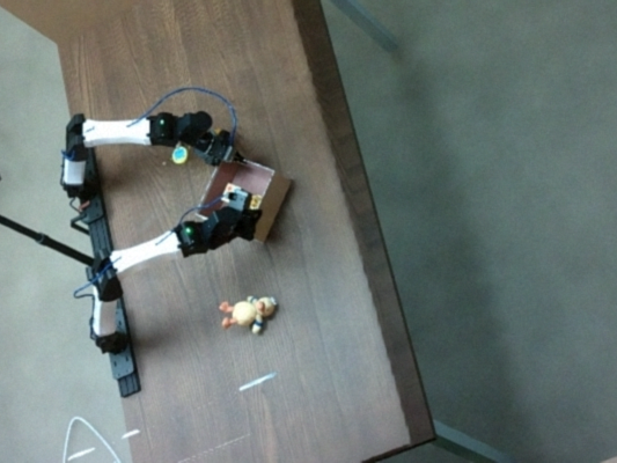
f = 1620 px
The actual distance between pixel (325, 318) and pixel (141, 431) is close to 0.63 meters.
The actual distance between pixel (180, 354) and pixel (616, 87) is close to 1.59 meters.
The actual distance between pixel (543, 335) and pixel (476, 367) is close to 0.23 meters.
Pixel (476, 367) has a depth from the camera of 4.91 meters.
The distance between the camera and pixel (180, 354) comes out to 4.50 meters.
